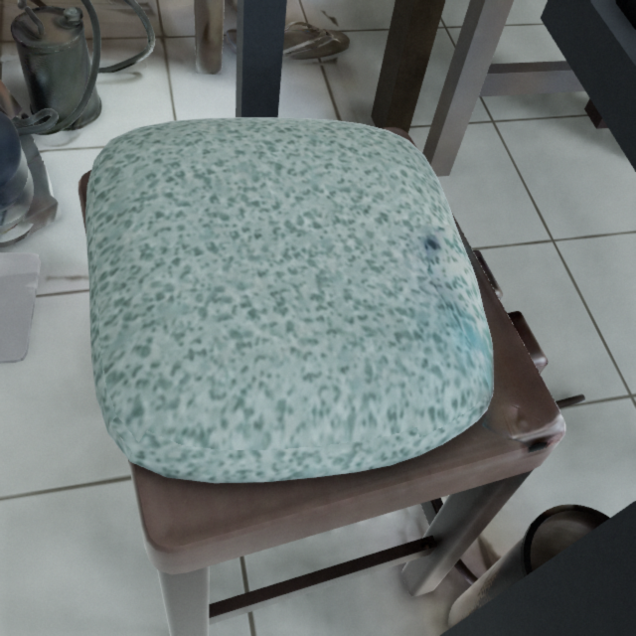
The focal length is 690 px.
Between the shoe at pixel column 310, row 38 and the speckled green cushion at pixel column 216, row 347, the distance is 1.150 m.
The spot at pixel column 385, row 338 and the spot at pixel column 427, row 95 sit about 1.049 m from each other.
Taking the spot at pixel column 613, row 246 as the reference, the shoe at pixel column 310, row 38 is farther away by 0.212 m.
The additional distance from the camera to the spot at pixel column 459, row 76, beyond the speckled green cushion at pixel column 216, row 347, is 0.637 m.
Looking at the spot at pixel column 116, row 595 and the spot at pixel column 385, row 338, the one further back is the spot at pixel column 116, row 595.
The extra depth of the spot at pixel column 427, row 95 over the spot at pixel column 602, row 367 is 0.317 m.
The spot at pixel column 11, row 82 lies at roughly 1.276 m from the camera.
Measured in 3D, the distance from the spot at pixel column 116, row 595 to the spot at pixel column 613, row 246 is 0.963 m.
